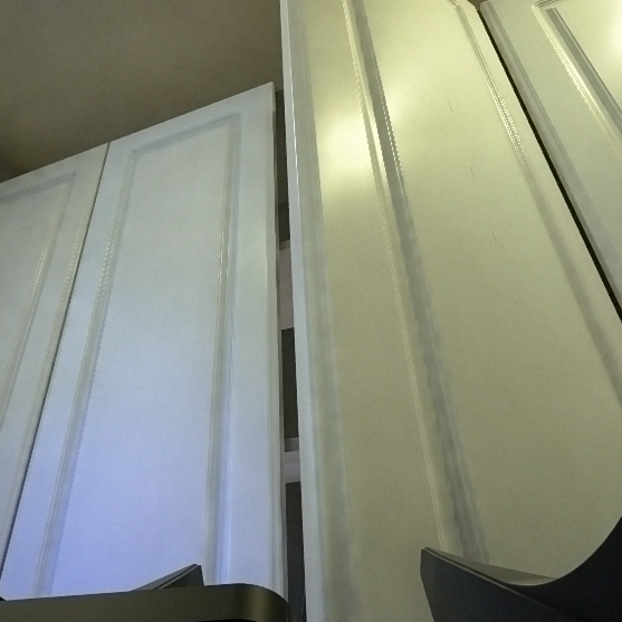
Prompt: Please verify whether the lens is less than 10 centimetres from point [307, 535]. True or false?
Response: false

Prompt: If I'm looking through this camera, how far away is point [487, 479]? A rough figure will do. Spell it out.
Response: twenty-two centimetres

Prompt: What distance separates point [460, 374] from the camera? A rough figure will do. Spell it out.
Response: twenty-five centimetres

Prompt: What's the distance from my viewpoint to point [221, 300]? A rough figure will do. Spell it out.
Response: sixty-two centimetres

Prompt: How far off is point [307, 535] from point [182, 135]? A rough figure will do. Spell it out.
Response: eighty-three centimetres

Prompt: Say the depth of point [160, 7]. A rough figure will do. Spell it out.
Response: eighty-two centimetres

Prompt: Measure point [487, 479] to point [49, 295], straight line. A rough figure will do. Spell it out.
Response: seventy-six centimetres

